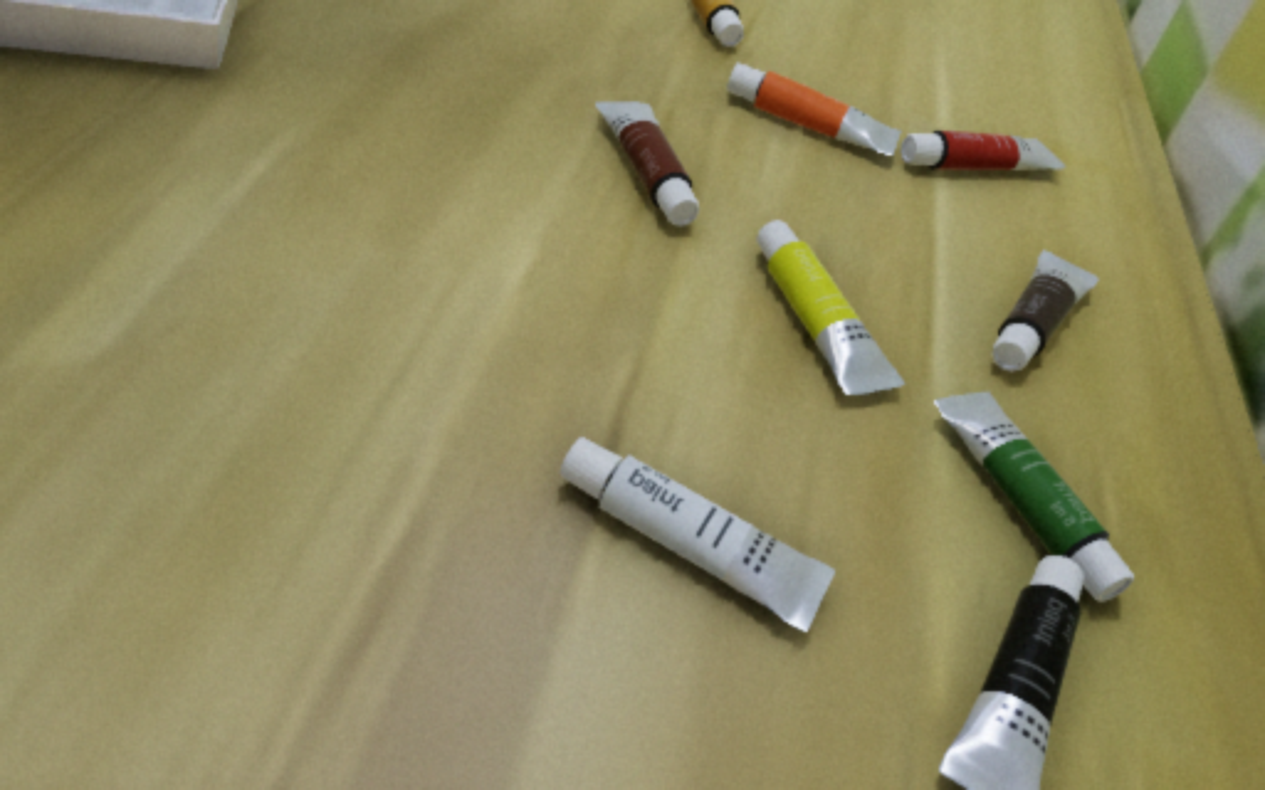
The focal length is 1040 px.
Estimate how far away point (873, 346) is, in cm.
28.3
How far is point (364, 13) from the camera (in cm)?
36.9
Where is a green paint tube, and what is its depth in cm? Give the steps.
Pixel: (1024, 480)
Edge pixels: (999, 488), (1040, 454)
Apparent size = sqrt((1040 - 999)^2 + (488 - 454)^2) = 53 px
Physical size ≈ 1.3 cm
Distance = focal length * physical size / apparent size = 1040 * 1.3 / 53 = 25.5 cm
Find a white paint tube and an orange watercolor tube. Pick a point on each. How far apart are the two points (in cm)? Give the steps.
White paint tube: at (685, 524), depth ≈ 22.5 cm
Orange watercolor tube: at (774, 95), depth ≈ 36.8 cm
Gap across the image ≈ 14.0 cm
Depth gap = 36.8 - 22.5 = 14.3 cm
Distance = sqrt(gap across the image^2 + depth gap^2) = sqrt(14.0^2 + 14.3^2) = 20.0 cm
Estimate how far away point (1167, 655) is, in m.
0.240
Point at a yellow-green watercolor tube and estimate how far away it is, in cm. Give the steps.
Pixel: (796, 262)
Edge pixels: (813, 335), (852, 308)
Apparent size = sqrt((852 - 813)^2 + (335 - 308)^2) = 47 px
Physical size ≈ 1.3 cm
Distance = focal length * physical size / apparent size = 1040 * 1.3 / 47 = 28.8 cm
